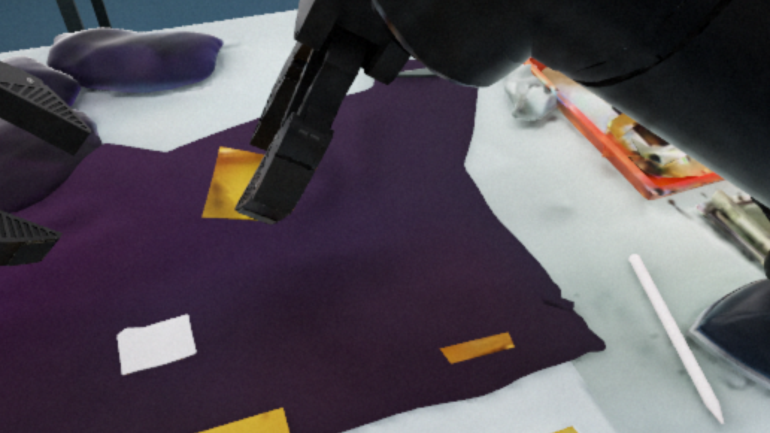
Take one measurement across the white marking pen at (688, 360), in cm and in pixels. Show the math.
Real size ≈ 15.2 cm
Opposite edges: (632, 255), (723, 424)
Apparent size = √((723 − 632)² + (424 − 255)²) = 192 px
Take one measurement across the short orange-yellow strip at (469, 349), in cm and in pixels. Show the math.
Real size ≈ 5.7 cm
Opposite edges: (444, 356), (511, 339)
Apparent size = √((511 − 444)² + (356 − 339)²) = 69 px
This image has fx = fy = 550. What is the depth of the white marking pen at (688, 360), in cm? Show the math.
Depth = focal length × real size / apparent size = 550 × 15.2 / 192 = 43.5 cm
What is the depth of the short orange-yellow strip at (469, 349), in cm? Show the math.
Depth = focal length × real size / apparent size = 550 × 5.7 / 69 = 45.4 cm
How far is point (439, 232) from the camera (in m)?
0.513
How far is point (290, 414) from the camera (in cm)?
39.9
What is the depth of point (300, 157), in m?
0.301
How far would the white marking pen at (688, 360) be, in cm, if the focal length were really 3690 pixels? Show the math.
Depth = focal length × real size / apparent size = 3690 × 15.2 / 192 = 292.1 cm
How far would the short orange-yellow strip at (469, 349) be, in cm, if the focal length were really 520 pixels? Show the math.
Depth = focal length × real size / apparent size = 520 × 5.7 / 69 = 43.0 cm
